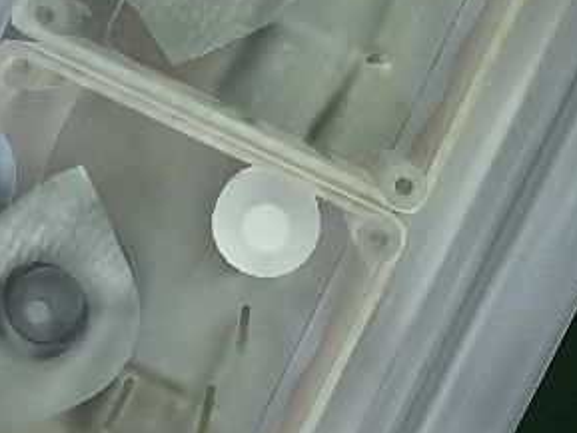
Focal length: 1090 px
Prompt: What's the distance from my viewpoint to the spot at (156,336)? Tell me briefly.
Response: It's 152 mm away.

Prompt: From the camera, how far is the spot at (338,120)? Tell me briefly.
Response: Looks like 148 mm.

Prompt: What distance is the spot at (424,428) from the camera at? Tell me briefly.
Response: Around 152 mm.

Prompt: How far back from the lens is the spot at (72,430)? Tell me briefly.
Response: Roughly 153 mm.

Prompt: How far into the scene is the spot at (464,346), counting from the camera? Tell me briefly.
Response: Roughly 150 mm from the viewpoint.

